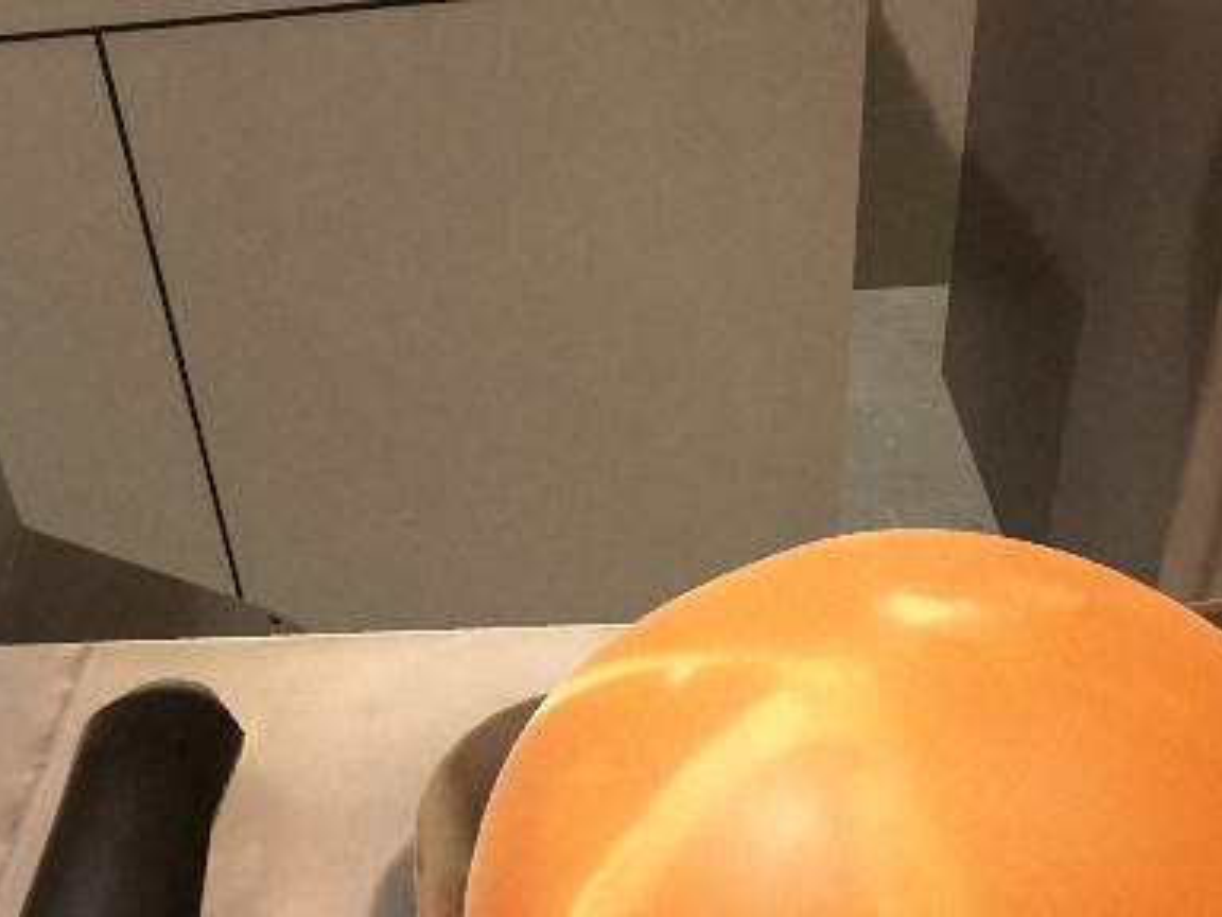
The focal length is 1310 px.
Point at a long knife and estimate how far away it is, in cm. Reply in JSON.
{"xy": [100, 848], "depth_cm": 19.3}
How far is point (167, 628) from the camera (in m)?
0.948
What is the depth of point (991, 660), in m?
0.132
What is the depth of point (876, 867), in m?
0.117
